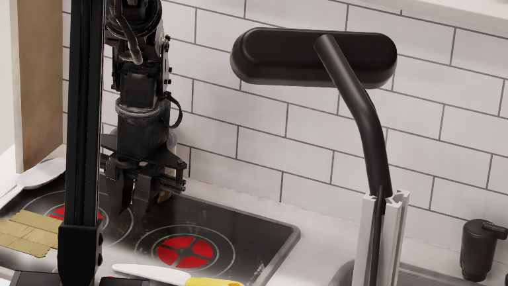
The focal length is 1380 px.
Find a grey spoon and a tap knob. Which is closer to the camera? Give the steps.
Grey spoon: pixel (40, 179), depth ≈ 133.4 cm
Tap knob: pixel (488, 234), depth ≈ 121.0 cm
Depths: 121.0 < 133.4
Closer to the camera: tap knob
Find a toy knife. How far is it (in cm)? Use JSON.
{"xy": [163, 273], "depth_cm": 120.3}
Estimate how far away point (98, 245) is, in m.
0.901
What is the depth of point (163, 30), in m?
1.163
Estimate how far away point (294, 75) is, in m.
0.759
